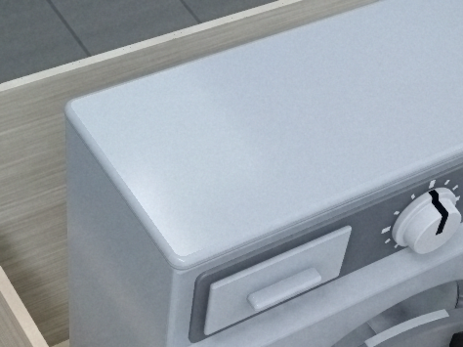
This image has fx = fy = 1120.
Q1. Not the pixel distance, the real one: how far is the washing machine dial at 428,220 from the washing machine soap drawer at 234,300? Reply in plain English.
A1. About 13.8 centimeters.

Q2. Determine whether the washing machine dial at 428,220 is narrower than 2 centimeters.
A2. No

